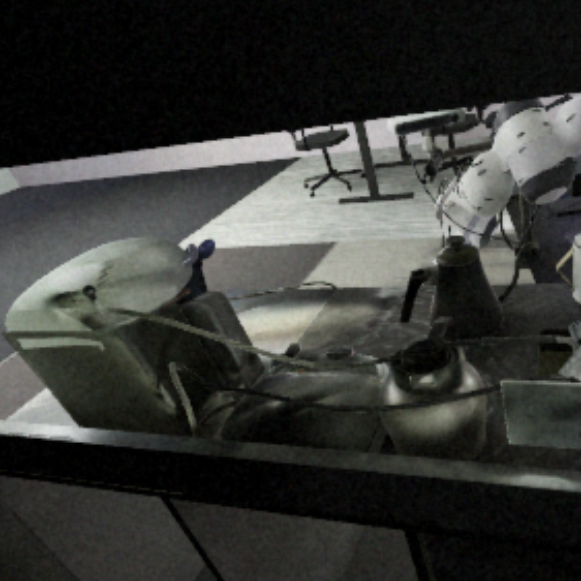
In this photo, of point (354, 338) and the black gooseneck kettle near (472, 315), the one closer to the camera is the black gooseneck kettle near (472, 315).
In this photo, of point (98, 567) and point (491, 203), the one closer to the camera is point (491, 203).
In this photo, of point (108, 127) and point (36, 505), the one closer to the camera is point (108, 127).
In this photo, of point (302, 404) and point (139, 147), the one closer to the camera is point (139, 147).
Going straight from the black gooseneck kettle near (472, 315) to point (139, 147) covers 63.2 cm.
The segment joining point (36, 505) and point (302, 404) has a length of 77.0 cm.
